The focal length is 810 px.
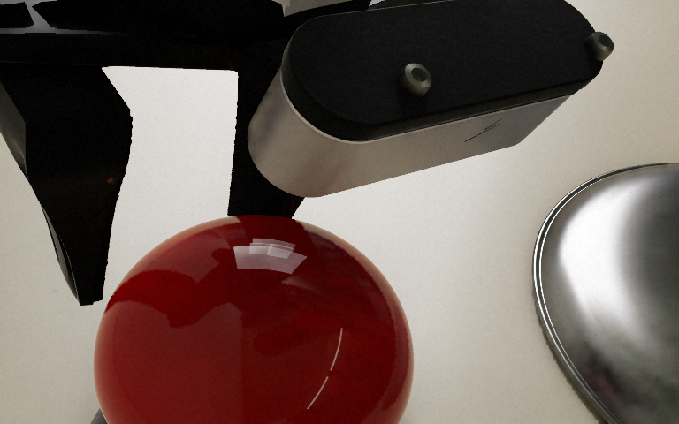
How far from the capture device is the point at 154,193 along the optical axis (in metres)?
0.34

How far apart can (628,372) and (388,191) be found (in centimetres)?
12.9

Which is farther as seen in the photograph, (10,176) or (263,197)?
(10,176)

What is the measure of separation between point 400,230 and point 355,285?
0.12m

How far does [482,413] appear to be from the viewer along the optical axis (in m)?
0.28

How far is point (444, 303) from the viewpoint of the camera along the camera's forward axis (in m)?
0.31

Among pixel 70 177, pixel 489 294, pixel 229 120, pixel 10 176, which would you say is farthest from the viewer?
pixel 229 120

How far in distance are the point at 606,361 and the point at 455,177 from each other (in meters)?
0.12

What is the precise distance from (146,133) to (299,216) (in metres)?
0.09

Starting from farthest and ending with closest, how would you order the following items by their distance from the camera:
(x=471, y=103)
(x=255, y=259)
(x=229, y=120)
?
(x=229, y=120) > (x=255, y=259) > (x=471, y=103)

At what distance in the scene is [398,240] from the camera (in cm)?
33.6

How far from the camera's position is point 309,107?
0.13 meters

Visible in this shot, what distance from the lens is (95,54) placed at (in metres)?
0.18

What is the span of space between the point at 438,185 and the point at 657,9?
26.0 cm

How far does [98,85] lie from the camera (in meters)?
0.19

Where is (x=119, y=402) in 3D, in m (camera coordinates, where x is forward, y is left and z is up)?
(0.205, 0.056, -0.048)

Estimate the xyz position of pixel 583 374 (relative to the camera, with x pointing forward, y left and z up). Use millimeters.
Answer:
(288, -87, -58)

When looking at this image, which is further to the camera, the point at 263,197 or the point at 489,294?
the point at 489,294

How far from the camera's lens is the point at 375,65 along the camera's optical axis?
135 millimetres

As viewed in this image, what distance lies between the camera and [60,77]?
0.614 feet

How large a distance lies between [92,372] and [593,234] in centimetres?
20.0

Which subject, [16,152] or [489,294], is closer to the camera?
[16,152]

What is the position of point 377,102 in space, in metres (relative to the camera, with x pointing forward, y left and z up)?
(0.131, -0.006, 0.018)
